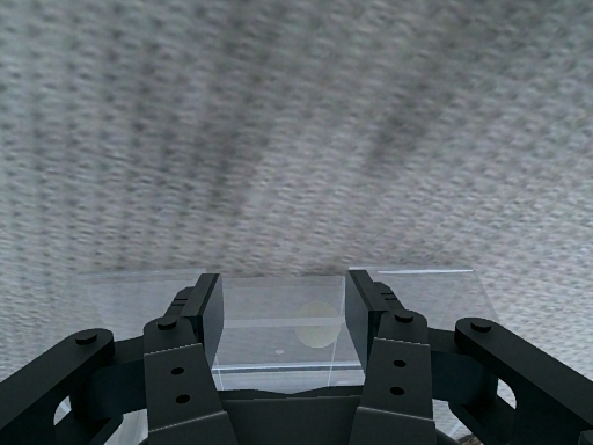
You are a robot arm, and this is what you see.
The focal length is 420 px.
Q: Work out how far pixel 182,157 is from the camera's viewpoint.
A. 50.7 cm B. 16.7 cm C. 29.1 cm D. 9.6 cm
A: B
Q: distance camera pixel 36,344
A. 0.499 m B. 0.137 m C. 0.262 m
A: C
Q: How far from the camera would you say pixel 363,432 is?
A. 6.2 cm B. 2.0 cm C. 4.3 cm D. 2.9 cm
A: A
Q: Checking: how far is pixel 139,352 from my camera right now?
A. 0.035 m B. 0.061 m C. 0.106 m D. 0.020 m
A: C
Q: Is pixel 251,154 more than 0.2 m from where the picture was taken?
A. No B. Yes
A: A
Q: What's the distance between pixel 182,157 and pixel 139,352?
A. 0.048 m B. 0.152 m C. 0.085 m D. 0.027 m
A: C
